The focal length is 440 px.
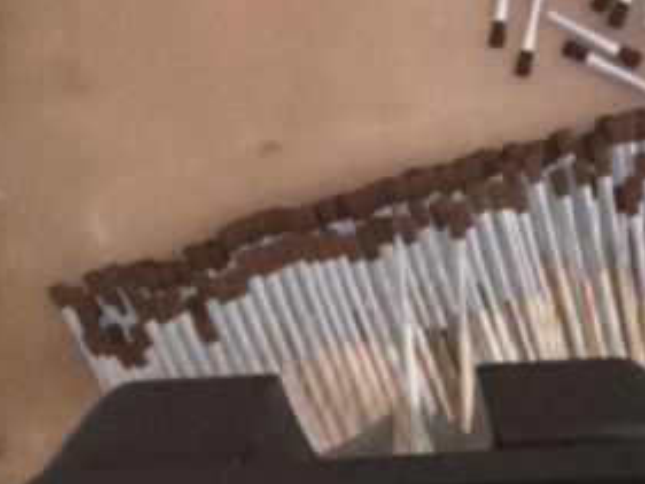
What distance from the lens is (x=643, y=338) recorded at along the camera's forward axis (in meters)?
0.143

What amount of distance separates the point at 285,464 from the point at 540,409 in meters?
0.024

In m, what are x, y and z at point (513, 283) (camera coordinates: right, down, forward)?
(0.070, 0.014, 0.145)

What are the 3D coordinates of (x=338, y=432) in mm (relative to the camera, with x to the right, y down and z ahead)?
(10, 65, 165)

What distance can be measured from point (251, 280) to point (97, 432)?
0.110 m

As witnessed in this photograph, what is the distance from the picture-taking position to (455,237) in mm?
134

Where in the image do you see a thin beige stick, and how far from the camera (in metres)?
[405,319], 0.145 metres

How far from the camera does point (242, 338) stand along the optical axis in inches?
6.52

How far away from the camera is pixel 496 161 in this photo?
0.143m

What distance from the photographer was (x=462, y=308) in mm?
138

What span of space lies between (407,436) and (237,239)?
0.304 ft

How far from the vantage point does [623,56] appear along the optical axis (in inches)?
5.33

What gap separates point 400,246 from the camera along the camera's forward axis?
141 mm

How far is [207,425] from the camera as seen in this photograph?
50mm
